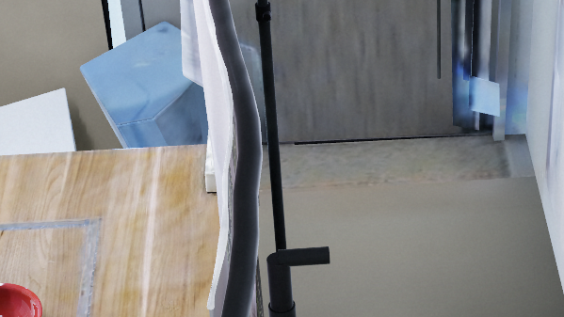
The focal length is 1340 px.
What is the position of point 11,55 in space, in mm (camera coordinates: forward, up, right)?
(3729, 286, -751)

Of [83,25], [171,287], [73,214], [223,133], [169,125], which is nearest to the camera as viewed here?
[223,133]

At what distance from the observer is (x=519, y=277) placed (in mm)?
3466

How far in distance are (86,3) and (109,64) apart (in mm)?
190

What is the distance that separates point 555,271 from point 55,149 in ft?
4.418

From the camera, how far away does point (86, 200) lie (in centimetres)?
241.2

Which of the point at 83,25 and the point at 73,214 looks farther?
the point at 83,25

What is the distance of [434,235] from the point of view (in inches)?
142.61

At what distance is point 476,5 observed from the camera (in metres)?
3.601

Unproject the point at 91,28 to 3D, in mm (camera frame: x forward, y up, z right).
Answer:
(3685, 358, -523)

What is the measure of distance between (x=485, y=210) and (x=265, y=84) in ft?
4.583

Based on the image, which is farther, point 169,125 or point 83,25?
point 83,25

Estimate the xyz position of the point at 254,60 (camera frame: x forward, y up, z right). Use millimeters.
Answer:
(3829, 281, -78)

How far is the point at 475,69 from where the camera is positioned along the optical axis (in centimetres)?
372.4

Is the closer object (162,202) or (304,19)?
(162,202)

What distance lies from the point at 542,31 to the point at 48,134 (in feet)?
4.418

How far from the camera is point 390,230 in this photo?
11.973 feet

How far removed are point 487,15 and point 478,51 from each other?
11.5cm

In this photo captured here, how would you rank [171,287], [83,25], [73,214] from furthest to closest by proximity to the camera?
[83,25], [73,214], [171,287]

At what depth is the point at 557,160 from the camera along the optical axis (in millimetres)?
3409

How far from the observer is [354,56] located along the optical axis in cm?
381.8

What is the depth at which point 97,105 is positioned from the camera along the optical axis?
12.590 feet

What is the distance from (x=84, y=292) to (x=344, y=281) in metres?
1.374
